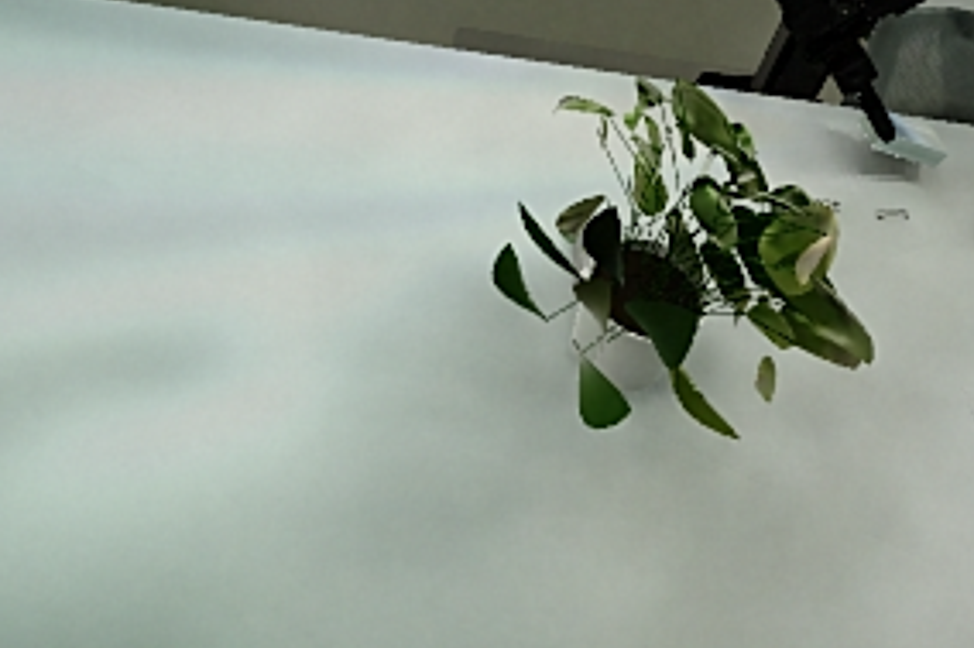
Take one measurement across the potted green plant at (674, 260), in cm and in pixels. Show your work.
Physical size ≈ 21.2 cm
Endpoints: (573, 291), (832, 213)
Apparent size = √((832 − 573)² + (291 − 213)²) = 270 px
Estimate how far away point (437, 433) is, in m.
0.707
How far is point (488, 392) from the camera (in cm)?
74.8
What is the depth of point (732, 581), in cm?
67.6
